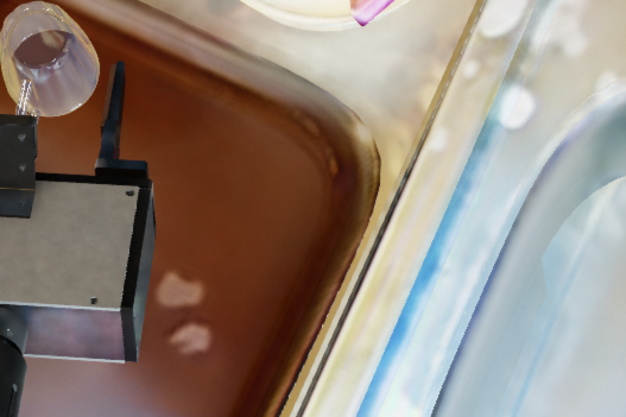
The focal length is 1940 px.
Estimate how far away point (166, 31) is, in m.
1.07
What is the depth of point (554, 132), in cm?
105.2
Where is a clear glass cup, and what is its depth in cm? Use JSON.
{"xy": [39, 38], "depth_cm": 103.6}
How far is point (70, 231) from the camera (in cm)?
95.0
